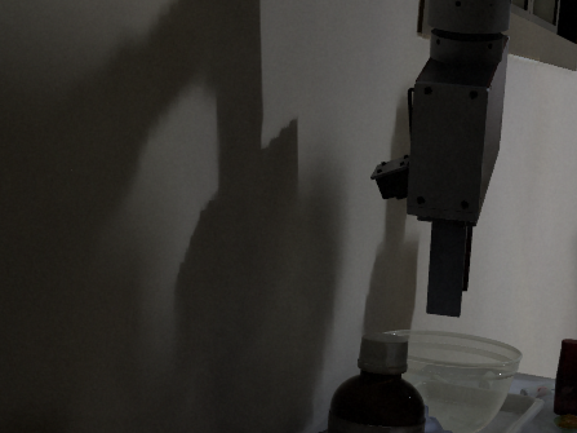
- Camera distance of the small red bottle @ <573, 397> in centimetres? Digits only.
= 102.0
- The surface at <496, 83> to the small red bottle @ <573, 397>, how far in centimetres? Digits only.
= 32.1
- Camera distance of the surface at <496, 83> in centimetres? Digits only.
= 81.2
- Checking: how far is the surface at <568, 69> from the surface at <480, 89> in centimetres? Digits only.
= 178.6
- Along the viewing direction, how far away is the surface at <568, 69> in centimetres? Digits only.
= 247.7
